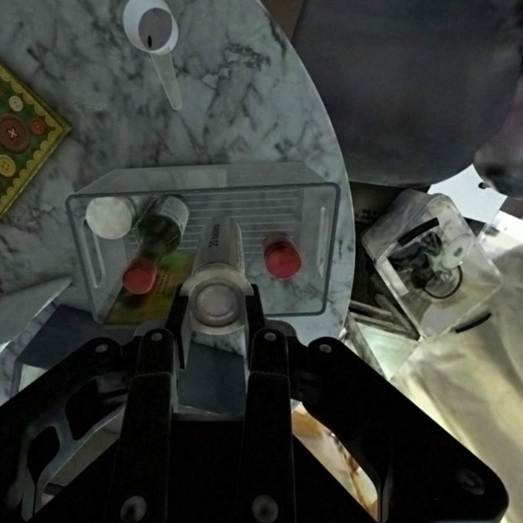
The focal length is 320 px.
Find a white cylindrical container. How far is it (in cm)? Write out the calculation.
Location: (223, 229)
Endpoints: (198, 244), (242, 246)
Size in the image = sqrt((242 - 198)^2 + (246 - 244)^2) = 44 px
Actual size: about 2.6 cm
Distance = focal length * actual size / size in the image = 320 * 2.6 / 44 = 18.9 cm
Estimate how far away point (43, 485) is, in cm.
9.2
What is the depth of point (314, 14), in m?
0.58
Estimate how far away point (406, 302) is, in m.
1.38
